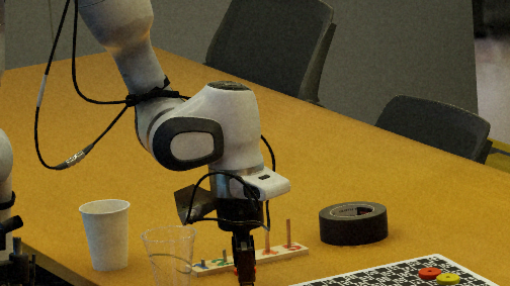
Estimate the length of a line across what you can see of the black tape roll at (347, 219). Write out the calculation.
Physical span ≈ 12.0 cm
Edge pixels: (318, 226), (387, 221)
Span in pixels = √((387 - 318)² + (226 - 221)²) = 69 px
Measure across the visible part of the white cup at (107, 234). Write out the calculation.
Physical span ≈ 7.2 cm
Edge pixels: (86, 234), (128, 234)
Span in pixels = 128 - 86 = 42 px
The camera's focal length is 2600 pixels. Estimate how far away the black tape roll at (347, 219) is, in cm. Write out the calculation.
Depth = focal length × physical span / span in pixels = 2600 × 12.0 / 69 = 452.2 cm
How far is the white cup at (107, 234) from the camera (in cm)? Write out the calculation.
Depth = focal length × physical span / span in pixels = 2600 × 7.2 / 42 = 445.7 cm
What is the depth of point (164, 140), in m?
4.028
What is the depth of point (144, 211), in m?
4.843
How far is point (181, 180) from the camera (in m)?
5.048
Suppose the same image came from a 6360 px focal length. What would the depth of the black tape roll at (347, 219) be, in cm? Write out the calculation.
Depth = focal length × physical span / span in pixels = 6360 × 12.0 / 69 = 1106.1 cm
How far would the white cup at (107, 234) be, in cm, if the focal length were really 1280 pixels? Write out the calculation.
Depth = focal length × physical span / span in pixels = 1280 × 7.2 / 42 = 219.4 cm
